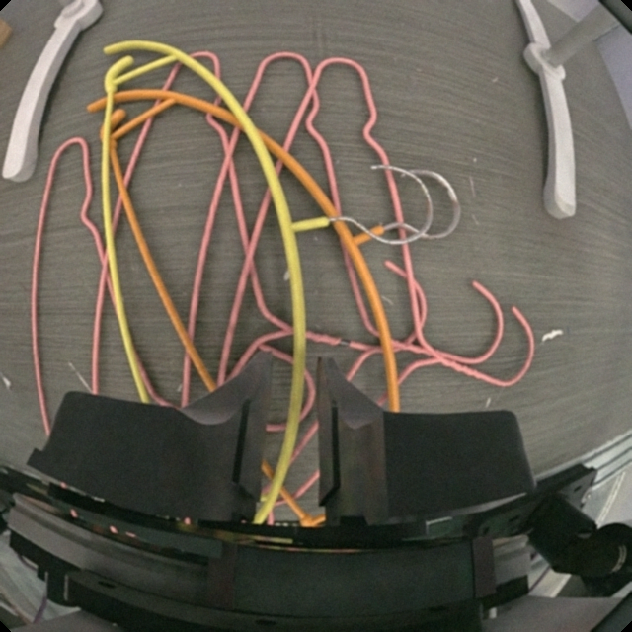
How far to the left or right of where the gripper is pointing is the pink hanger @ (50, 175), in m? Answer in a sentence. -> That's 0.196 metres to the left.
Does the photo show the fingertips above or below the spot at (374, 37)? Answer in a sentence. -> The fingertips appear below the spot at (374, 37) in the photo.
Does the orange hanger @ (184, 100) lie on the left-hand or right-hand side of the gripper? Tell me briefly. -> My answer: left.
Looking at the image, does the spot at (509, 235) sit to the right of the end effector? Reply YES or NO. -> YES.
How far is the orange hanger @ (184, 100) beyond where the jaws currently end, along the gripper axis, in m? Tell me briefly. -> Around 0.125 metres to go.
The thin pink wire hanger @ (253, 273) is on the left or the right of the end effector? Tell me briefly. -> Hmm, left.
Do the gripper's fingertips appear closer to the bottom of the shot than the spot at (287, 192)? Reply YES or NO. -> YES.
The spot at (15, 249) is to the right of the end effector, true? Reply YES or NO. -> NO.
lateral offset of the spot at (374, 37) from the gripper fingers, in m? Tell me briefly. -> 0.058 metres to the right or so.
